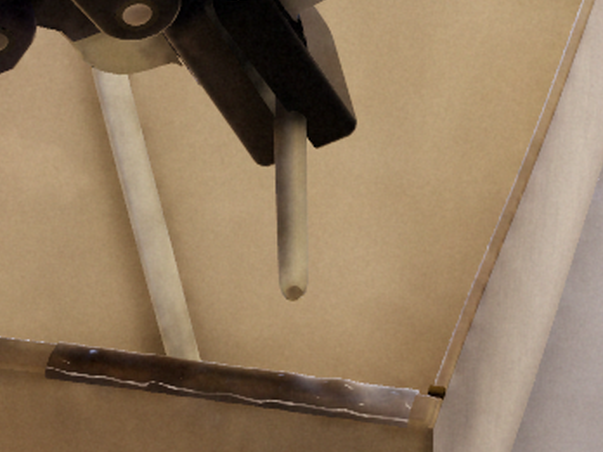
Tell me how far into the scene point (491, 198) sits, measured from the camera.
(a) 0.253 m
(b) 0.670 m
(c) 0.412 m
(d) 0.156 m
b
Of the two, point (293, 435) and the wooden chopstick seen at (156, 260), which one is farther back?
(a) point (293, 435)
(b) the wooden chopstick seen at (156, 260)
b
Camera-to-point (423, 163) range?
(a) 0.680 m
(b) 0.324 m
(c) 0.154 m
a
What is the distance between the camera and point (137, 101)?
(a) 0.345 m
(b) 0.696 m
b
